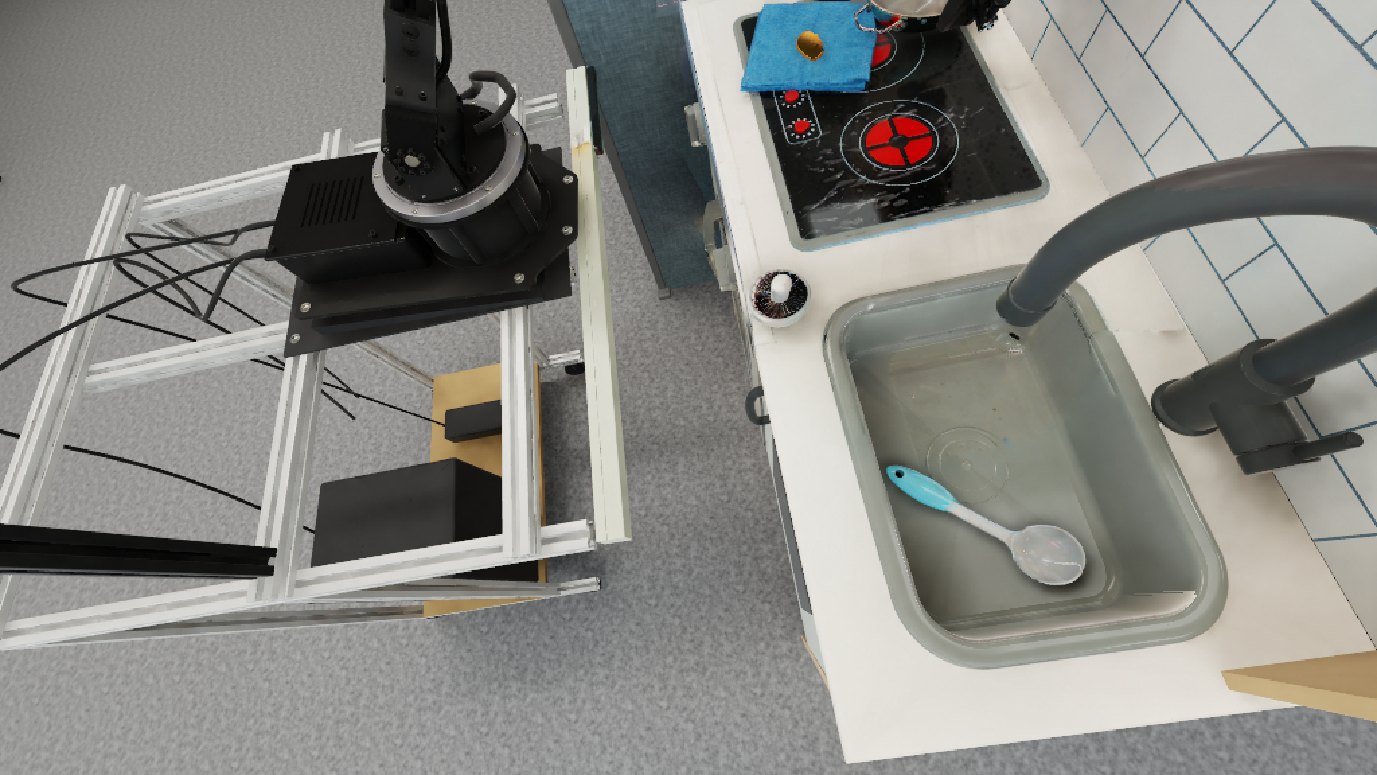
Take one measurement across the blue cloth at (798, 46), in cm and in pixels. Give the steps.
True size: about 11.0 cm
Edge pixels: (750, 47), (875, 45)
Apparent size = sqrt((875 - 750)^2 + (47 - 45)^2) = 125 px
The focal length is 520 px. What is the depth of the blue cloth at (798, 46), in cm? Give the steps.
Depth = focal length * true size / apparent size = 520 * 11.0 / 125 = 45.8 cm
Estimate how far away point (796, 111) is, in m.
0.456
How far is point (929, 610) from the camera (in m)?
0.361
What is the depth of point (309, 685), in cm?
97.9
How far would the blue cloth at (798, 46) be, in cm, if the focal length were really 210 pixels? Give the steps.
Depth = focal length * true size / apparent size = 210 * 11.0 / 125 = 18.5 cm
